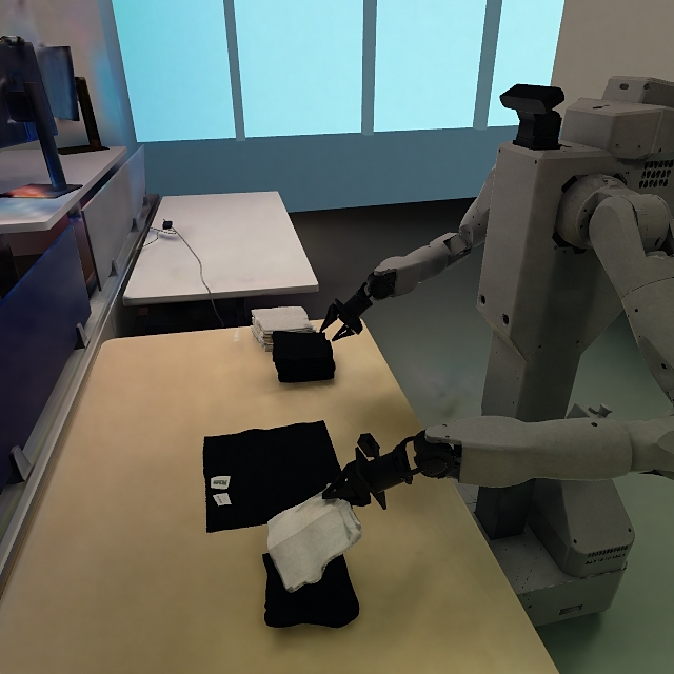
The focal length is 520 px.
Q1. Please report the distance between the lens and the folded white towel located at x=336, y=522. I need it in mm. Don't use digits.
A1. Nine hundred six millimetres.

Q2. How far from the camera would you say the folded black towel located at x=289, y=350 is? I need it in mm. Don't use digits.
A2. One thousand five hundred forty-one millimetres.

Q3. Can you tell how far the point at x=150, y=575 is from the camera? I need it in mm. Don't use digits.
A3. Nine hundred seventy-six millimetres.

